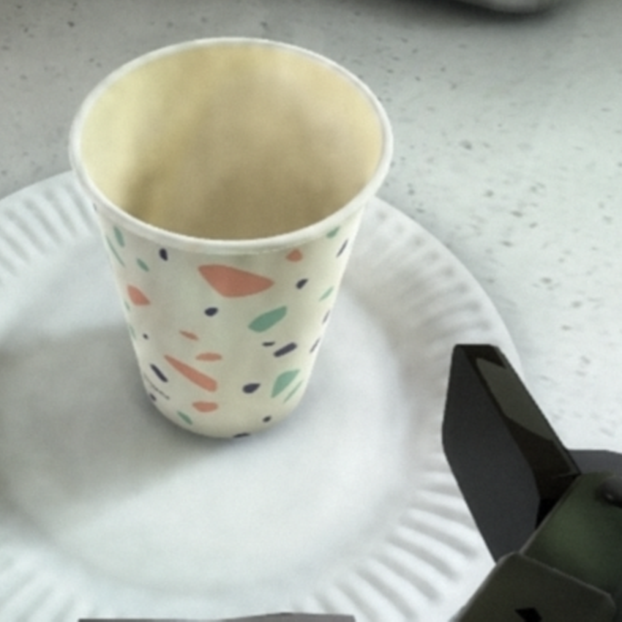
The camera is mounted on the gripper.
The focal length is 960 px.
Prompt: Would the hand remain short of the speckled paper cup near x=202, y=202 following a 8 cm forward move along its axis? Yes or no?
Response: Yes

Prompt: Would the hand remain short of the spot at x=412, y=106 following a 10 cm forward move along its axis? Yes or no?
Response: Yes

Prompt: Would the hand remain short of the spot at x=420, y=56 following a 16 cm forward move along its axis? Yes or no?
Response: Yes

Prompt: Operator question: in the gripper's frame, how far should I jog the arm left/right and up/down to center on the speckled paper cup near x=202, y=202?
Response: Right by 0.005 m, then down by 0.035 m

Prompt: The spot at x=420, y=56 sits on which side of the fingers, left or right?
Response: Right

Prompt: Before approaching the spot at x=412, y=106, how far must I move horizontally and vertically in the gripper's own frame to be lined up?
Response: Right by 0.108 m, then down by 0.038 m

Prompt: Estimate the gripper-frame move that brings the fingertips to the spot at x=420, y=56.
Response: Right by 0.118 m, then down by 0.023 m, then forward by 0.324 m

